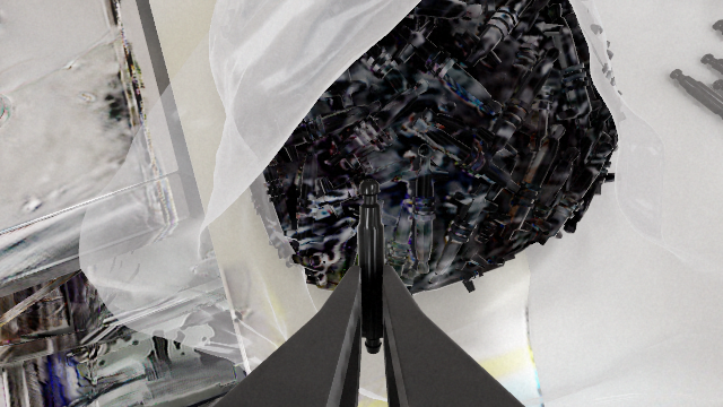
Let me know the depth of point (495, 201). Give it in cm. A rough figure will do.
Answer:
around 17 cm
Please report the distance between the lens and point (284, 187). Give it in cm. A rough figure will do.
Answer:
around 18 cm
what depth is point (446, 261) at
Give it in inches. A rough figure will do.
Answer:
around 7 in
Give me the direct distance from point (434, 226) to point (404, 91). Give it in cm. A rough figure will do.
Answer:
around 7 cm
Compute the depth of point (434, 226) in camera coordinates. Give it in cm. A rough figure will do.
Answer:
around 17 cm
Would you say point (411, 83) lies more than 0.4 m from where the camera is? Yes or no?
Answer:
no
